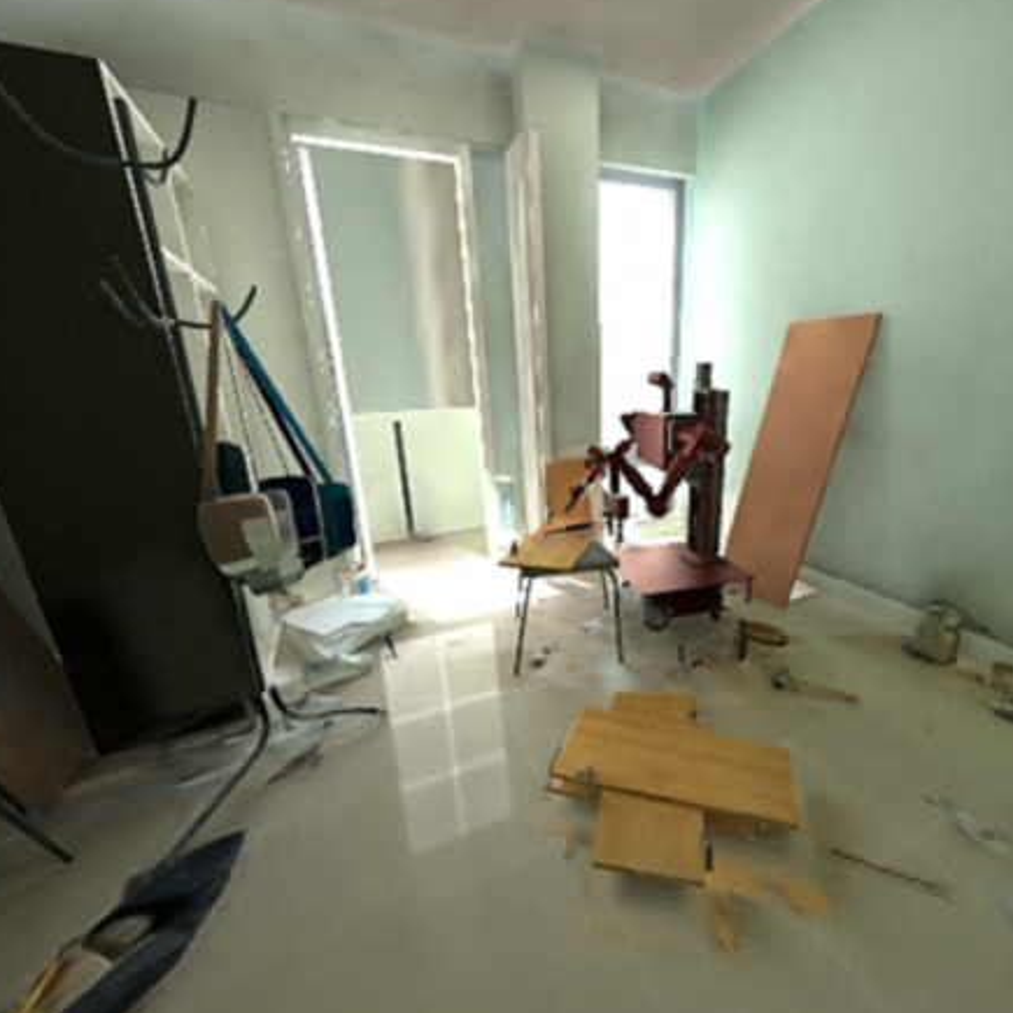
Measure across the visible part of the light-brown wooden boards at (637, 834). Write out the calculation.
Actual size ~ 28.7 cm
Edges: (596, 827), (712, 848)
Apparent size = sqrt((712 - 596)**2 + (848 - 827)**2) = 118 px
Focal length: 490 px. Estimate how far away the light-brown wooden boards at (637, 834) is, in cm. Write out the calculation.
Distance from the camera = focal length * actual size / apparent size = 490 * 28.7 / 118 = 119.2 cm
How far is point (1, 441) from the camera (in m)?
1.358
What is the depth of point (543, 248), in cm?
265.1
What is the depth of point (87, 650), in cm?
156.4
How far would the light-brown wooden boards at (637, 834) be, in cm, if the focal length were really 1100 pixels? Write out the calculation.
Distance from the camera = focal length * actual size / apparent size = 1100 * 28.7 / 118 = 267.5 cm
